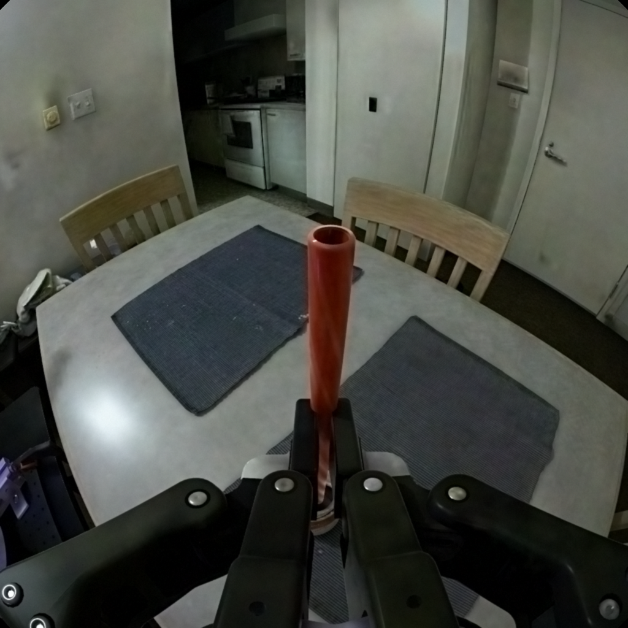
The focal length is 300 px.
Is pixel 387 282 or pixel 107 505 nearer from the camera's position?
pixel 107 505

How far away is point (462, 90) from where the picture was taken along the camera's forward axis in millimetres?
1156

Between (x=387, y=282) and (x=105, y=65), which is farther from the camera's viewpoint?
(x=105, y=65)

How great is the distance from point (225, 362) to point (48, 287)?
1.08 metres

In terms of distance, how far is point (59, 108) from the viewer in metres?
0.77

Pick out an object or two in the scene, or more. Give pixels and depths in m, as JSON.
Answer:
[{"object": "orange-red tube", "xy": [337, 246], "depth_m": 0.049}, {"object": "chair", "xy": [476, 248], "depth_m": 0.588}, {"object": "table mat", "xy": [214, 331], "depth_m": 0.503}]

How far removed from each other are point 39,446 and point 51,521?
120mm

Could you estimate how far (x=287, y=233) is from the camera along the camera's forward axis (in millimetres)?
740

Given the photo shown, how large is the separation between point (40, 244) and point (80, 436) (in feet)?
4.33

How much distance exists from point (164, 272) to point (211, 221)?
0.820ft

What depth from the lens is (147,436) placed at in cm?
36.1

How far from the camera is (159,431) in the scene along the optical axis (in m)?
0.37

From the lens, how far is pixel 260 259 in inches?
25.77

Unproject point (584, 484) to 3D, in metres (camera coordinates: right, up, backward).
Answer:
(0.413, -0.261, -0.273)

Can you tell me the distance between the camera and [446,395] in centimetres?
41.0

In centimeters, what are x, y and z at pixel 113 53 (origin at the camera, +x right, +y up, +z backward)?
(-92.5, 119.9, -78.7)

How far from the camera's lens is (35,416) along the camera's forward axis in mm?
374

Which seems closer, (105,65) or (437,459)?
(437,459)
